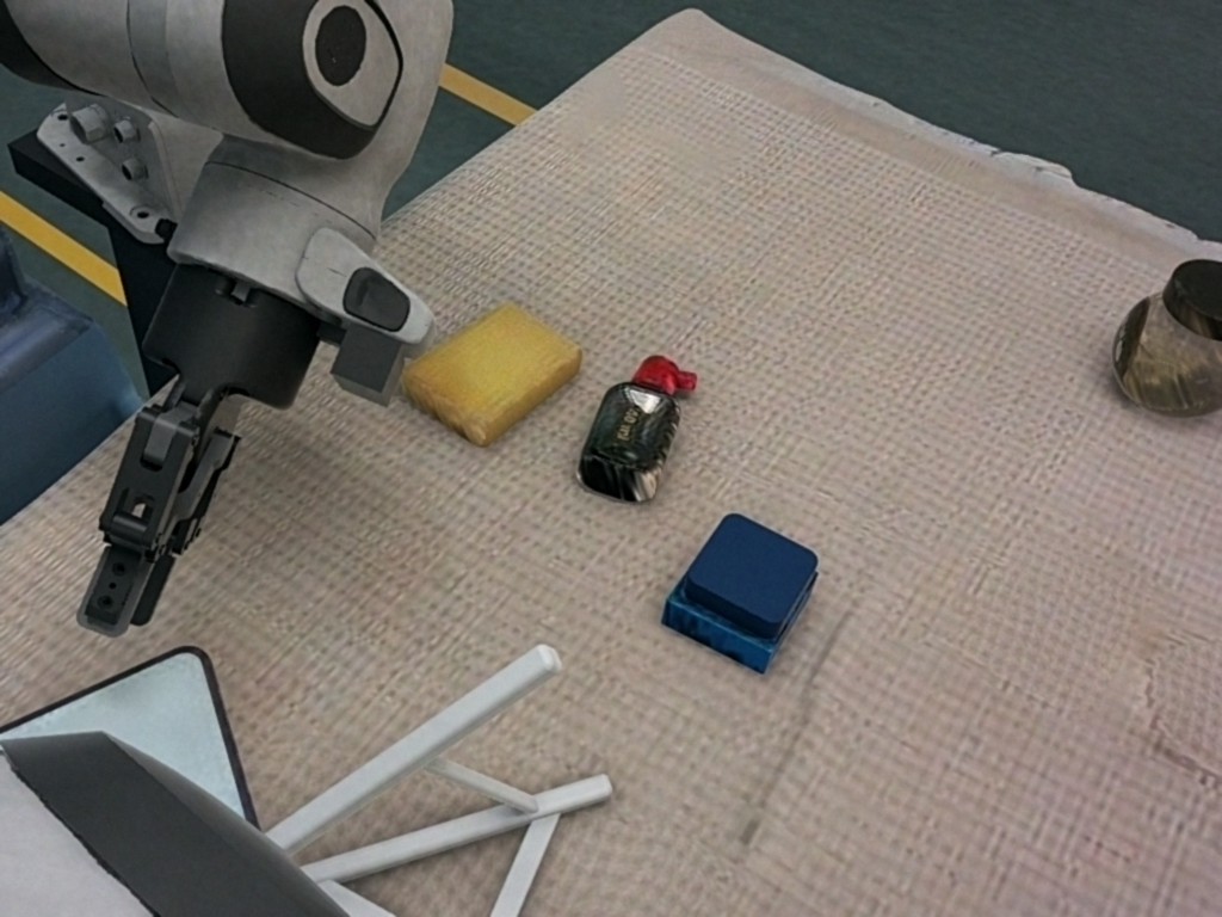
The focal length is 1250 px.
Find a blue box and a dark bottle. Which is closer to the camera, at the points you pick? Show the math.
Blue box: pixel (748, 572), depth ≈ 69.3 cm
Dark bottle: pixel (646, 435), depth ≈ 76.7 cm
Comparison: 69.3 < 76.7
Closer to the camera: blue box
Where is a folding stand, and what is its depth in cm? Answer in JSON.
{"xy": [476, 703], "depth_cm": 52.3}
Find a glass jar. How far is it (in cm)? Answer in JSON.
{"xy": [1172, 374], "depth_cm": 82.4}
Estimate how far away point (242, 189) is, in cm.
56.9
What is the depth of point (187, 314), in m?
0.571
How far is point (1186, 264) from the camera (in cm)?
82.9
